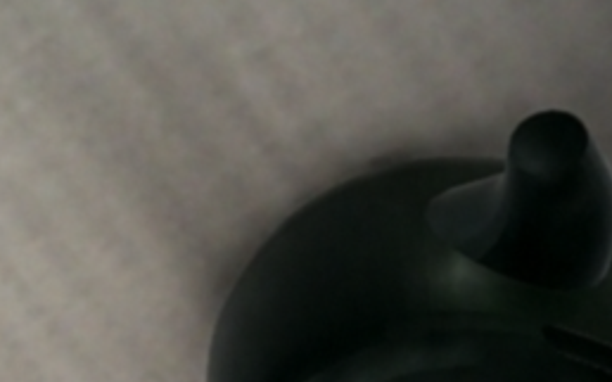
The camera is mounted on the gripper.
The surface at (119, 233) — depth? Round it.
about 0.22 meters
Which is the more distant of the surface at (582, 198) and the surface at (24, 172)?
the surface at (24, 172)
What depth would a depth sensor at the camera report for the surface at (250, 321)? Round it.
about 0.19 meters
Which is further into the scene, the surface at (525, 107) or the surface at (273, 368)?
the surface at (525, 107)
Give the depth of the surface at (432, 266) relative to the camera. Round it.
about 0.17 meters
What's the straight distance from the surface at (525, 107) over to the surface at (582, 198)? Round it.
about 0.06 meters
